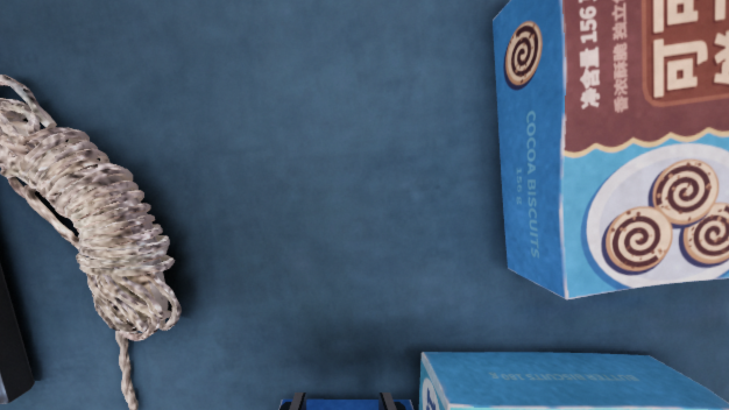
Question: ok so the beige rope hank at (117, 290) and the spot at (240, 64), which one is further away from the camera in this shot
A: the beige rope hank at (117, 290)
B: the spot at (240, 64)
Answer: B

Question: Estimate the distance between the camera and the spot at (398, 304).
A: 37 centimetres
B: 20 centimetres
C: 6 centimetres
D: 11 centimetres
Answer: B

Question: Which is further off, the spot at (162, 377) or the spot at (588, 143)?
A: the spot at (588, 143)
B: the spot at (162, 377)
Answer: B

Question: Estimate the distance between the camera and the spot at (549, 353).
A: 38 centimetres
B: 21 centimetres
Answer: B

